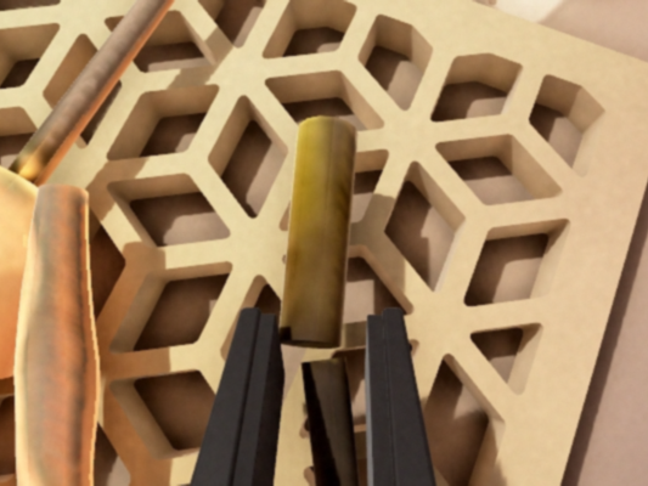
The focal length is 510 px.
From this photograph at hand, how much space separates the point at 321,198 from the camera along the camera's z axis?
11.3 cm

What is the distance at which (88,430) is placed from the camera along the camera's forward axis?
0.371ft

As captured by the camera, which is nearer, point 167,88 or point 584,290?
point 584,290

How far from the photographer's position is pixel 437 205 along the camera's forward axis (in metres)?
0.16

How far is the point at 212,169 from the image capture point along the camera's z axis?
151 millimetres

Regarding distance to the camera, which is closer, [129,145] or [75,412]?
[75,412]

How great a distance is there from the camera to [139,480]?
0.429 ft

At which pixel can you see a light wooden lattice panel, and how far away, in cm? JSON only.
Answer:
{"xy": [491, 51], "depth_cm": 15.7}

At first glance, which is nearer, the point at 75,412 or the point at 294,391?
the point at 75,412

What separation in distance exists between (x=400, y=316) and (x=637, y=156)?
0.10 m

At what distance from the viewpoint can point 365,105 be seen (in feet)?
0.52

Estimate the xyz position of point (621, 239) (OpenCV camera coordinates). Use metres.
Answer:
(0.085, -0.001, 0.141)

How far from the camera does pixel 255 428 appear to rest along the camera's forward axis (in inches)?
3.31

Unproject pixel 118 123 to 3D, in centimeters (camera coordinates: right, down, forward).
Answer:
(-6.2, -3.6, 15.5)

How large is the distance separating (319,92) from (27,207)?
0.09m

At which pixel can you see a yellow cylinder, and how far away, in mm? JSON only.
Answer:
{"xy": [333, 148], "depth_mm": 117}

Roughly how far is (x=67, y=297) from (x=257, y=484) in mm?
64

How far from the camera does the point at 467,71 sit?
0.17 m

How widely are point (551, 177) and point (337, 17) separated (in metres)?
0.09
